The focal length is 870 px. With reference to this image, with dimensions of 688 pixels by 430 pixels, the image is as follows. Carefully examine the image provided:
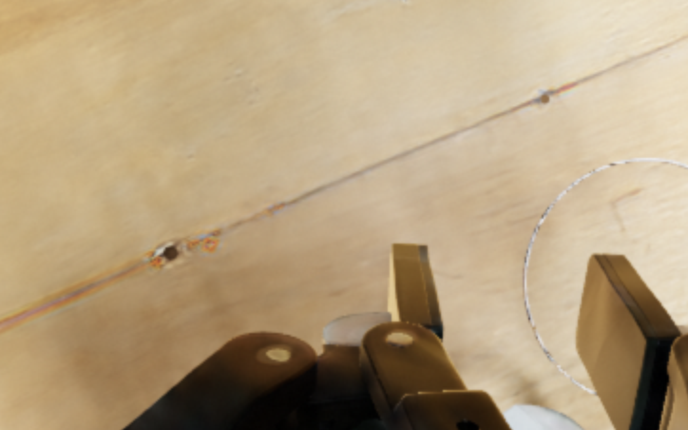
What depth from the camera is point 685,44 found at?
280 mm

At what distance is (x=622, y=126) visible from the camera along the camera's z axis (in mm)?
278

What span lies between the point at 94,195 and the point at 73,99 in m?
0.03

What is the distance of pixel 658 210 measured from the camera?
276 mm

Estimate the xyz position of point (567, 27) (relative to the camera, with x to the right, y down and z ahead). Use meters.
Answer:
(0.071, -0.059, 0.281)

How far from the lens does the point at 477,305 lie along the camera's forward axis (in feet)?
0.90

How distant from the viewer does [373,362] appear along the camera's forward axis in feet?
0.39

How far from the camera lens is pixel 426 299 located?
144 millimetres

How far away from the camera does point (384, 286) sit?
0.28 m

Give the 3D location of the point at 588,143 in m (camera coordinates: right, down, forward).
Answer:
(0.078, -0.022, 0.278)

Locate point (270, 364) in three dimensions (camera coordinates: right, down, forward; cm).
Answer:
(-1.0, 2.0, 11.8)

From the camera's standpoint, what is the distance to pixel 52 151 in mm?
279

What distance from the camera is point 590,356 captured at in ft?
0.54

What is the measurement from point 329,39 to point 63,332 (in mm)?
124
